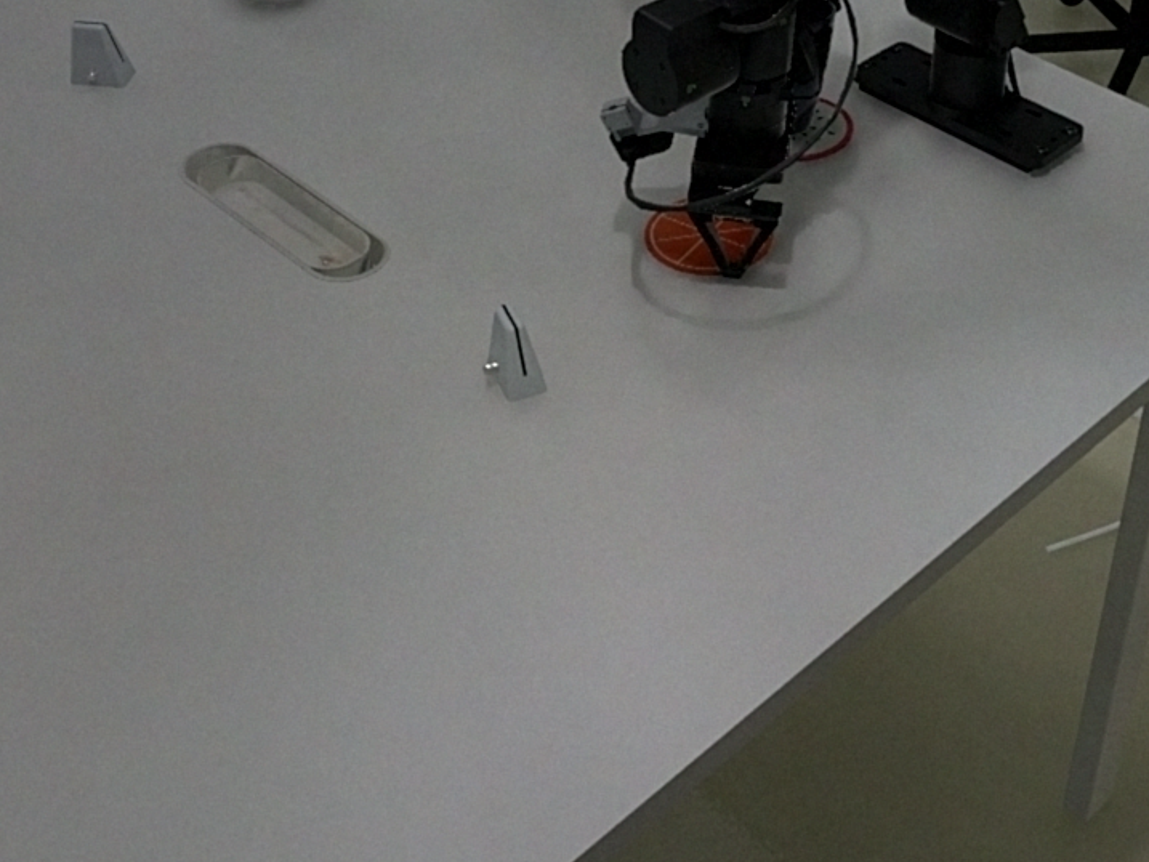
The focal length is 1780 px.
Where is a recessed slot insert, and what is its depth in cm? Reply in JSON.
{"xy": [322, 223], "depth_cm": 141.1}
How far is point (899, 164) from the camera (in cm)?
144.2
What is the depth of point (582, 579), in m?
1.095
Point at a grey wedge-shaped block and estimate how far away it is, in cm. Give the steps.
Location: (518, 350)
Edge pixels: (493, 320), (522, 398)
Apparent span = sqrt((522 - 493)**2 + (398 - 320)**2) = 83 px
Real span ~ 5.7 cm
Depth = focal length * real span / apparent span = 1780 * 5.7 / 83 = 122.2 cm
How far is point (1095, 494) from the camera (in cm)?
220.1
